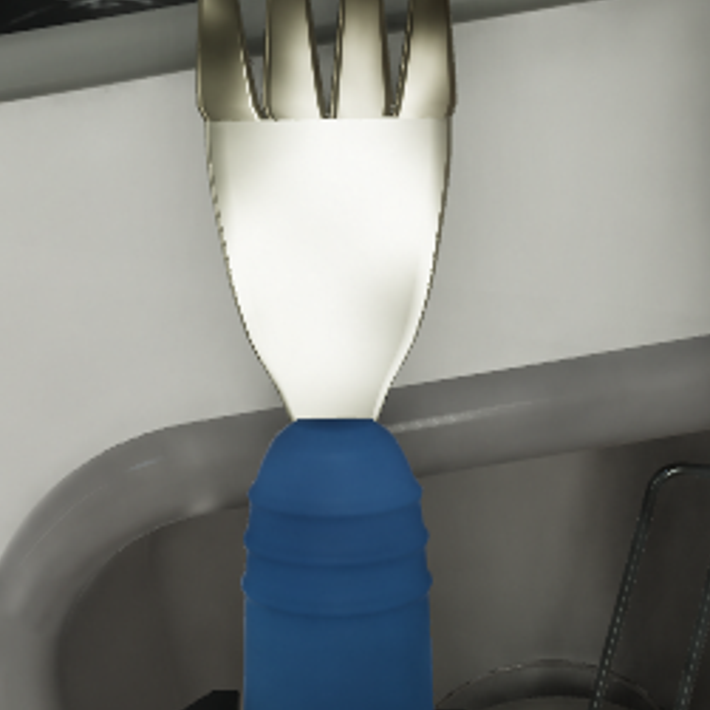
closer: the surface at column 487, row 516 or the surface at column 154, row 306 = surface at column 154, row 306
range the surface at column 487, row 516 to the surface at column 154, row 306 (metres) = 0.10
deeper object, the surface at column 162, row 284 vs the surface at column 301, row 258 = surface at column 162, row 284
